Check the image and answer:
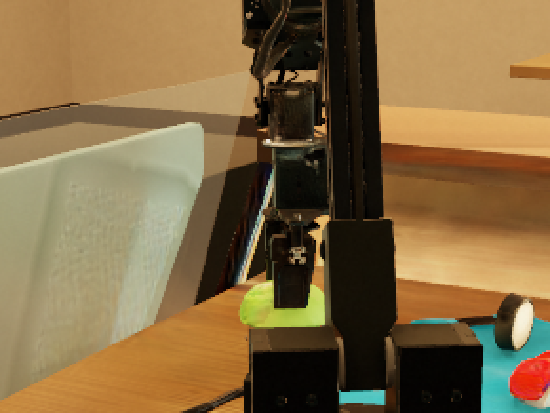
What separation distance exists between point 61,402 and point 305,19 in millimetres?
290

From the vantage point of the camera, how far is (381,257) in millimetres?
488

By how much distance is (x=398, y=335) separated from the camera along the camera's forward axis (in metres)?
0.482

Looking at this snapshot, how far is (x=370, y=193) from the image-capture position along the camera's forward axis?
19.50 inches

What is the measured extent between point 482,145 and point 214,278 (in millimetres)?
740

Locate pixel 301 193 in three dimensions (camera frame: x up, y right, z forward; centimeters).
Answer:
(0.9, 1.8, 82.4)

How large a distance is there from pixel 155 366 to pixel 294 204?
0.152 meters

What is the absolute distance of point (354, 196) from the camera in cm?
49.8

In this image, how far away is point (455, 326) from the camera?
49.4cm

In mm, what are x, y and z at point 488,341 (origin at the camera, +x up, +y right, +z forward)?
(-100, 157, 899)

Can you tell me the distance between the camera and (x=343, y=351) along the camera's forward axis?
1.561 ft

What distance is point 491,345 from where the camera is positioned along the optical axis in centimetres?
89.1

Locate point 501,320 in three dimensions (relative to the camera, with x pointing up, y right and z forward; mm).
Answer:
(-81, 160, 861)

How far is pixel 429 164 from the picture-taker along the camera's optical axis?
98.8cm

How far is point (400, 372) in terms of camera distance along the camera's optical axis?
470 millimetres

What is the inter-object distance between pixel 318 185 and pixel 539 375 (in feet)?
0.629
